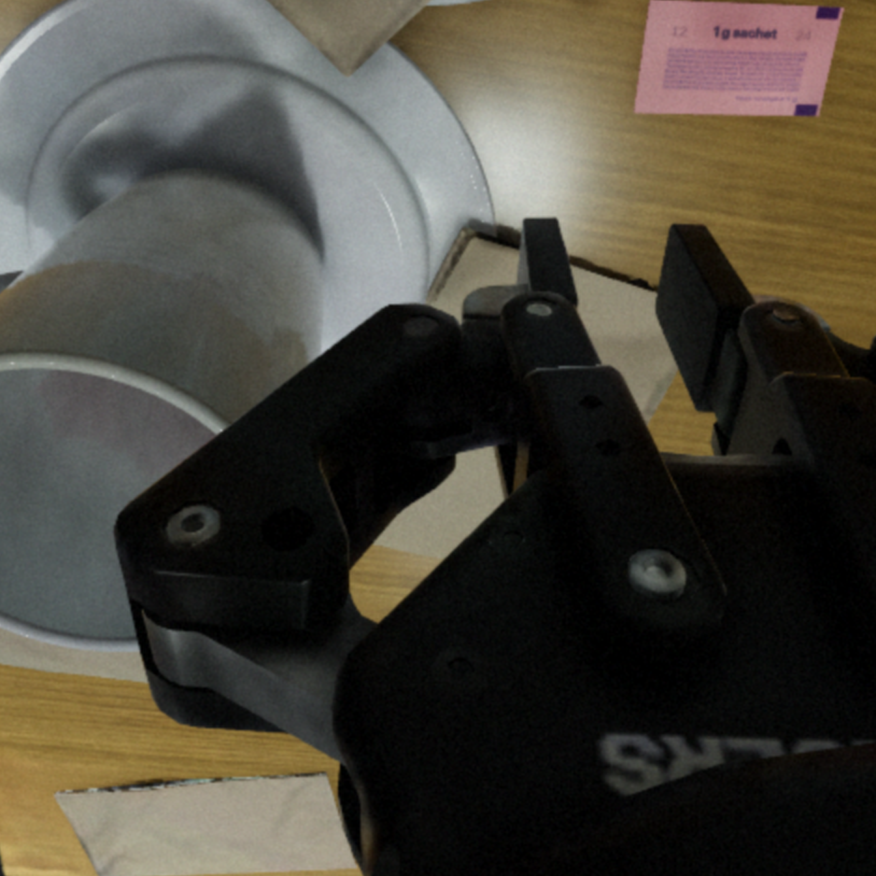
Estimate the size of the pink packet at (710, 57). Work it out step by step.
Real size ≈ 6.0 cm
Opposite edges: (642, 55), (830, 63)
Size in the image = √((830 − 642)² + (63 − 55)²) = 188 px
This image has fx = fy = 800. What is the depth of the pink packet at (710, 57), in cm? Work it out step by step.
Distance = focal length × real size / size in the image = 800 × 6.0 / 188 = 25.5 cm
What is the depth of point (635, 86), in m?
0.262
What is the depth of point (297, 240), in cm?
25.3
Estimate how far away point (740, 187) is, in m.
0.280
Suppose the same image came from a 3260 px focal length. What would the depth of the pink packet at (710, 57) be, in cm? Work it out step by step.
Distance = focal length × real size / size in the image = 3260 × 6.0 / 188 = 104.0 cm
